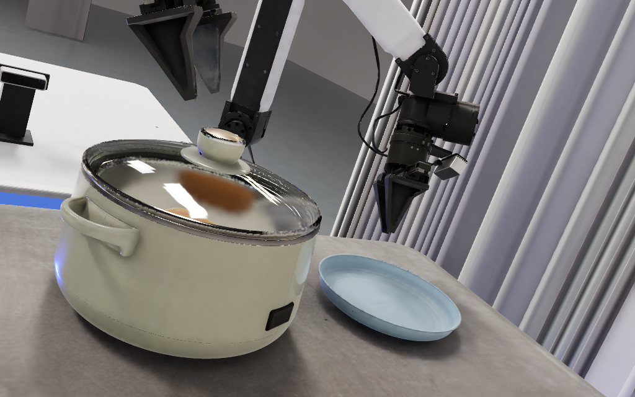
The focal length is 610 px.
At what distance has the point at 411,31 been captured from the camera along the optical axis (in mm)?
866

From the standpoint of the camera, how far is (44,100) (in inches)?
45.09

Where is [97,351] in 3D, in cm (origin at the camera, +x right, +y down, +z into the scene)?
(-19.1, 13.3, 52.8)

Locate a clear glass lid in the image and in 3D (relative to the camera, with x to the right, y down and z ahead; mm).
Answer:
(188,178), at (-114, -18, 536)

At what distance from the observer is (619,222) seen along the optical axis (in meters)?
1.456

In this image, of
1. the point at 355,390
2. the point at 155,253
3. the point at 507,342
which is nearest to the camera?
the point at 155,253

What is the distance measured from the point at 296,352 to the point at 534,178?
1.308m

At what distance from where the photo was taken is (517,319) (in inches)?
68.67

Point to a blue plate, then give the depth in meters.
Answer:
(382,299), 0.816 meters

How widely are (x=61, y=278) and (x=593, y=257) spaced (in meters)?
1.352

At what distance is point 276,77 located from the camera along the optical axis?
0.943 m

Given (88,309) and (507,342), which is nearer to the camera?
(88,309)

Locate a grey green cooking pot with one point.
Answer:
(168, 281)

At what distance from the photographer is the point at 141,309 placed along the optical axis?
0.508 metres

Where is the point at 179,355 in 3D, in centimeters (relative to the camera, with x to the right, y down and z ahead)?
(-12.1, 13.7, 53.1)

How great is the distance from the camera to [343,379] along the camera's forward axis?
24.03 inches

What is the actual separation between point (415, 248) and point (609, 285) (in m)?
0.672

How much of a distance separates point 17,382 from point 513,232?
155.9 centimetres

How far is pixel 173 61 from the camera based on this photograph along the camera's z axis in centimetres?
53.4

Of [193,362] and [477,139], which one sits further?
[477,139]
